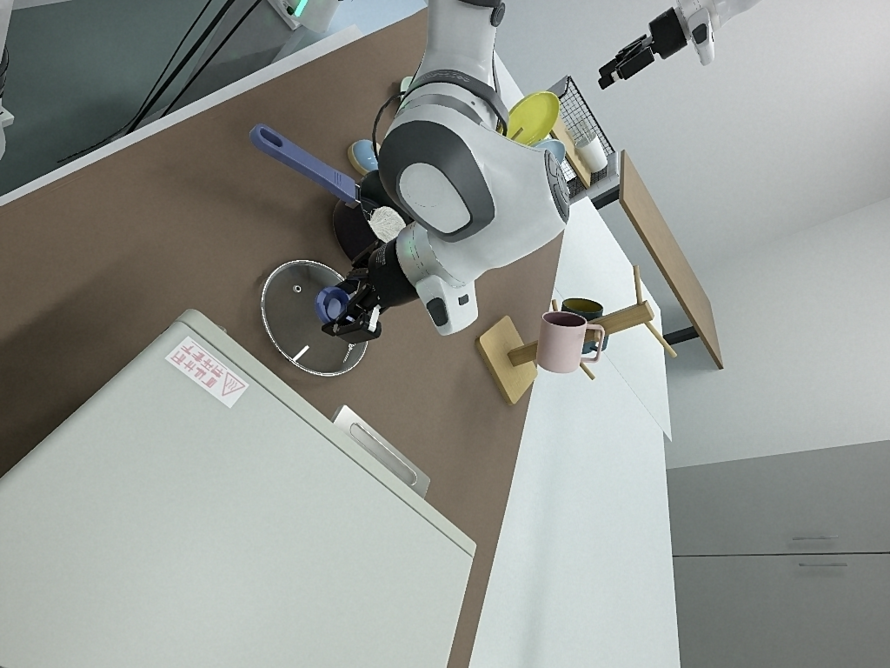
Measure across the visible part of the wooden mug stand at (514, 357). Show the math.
True size: about 16.3 cm
Endpoints: (495, 321), (529, 385)
Size in pixels = sqrt((529 - 495)^2 + (385 - 321)^2) = 72 px
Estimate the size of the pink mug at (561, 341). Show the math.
True size: about 11.9 cm
Endpoints: (538, 339), (602, 347)
Size in pixels = sqrt((602 - 538)^2 + (347 - 339)^2) = 64 px
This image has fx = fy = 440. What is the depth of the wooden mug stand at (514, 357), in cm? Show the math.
Depth = focal length * true size / size in pixels = 440 * 16.3 / 72 = 99.6 cm
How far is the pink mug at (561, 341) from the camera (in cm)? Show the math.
Depth = focal length * true size / size in pixels = 440 * 11.9 / 64 = 81.8 cm
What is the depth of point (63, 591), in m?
0.231
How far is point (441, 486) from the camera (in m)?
0.722
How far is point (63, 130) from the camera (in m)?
1.179
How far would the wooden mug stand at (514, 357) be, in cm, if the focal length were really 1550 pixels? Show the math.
Depth = focal length * true size / size in pixels = 1550 * 16.3 / 72 = 350.9 cm
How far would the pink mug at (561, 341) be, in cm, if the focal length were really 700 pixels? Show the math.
Depth = focal length * true size / size in pixels = 700 * 11.9 / 64 = 130.2 cm
